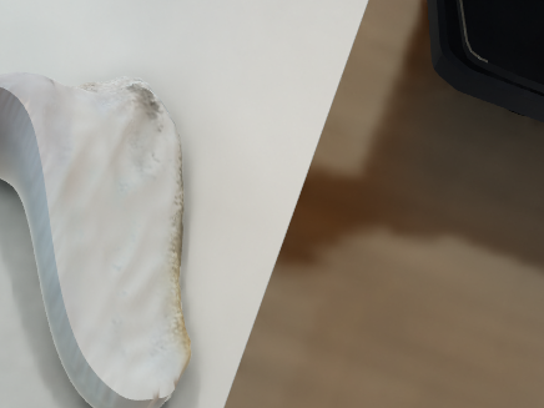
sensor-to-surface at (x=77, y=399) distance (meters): 1.53
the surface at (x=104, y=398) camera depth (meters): 1.48
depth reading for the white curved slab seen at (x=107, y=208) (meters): 1.51
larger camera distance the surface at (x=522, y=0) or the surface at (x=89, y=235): surface at (x=522, y=0)
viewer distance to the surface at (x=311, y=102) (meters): 1.63
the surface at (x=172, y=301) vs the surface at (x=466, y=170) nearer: surface at (x=172, y=301)
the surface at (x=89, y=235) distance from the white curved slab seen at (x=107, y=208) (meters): 0.03
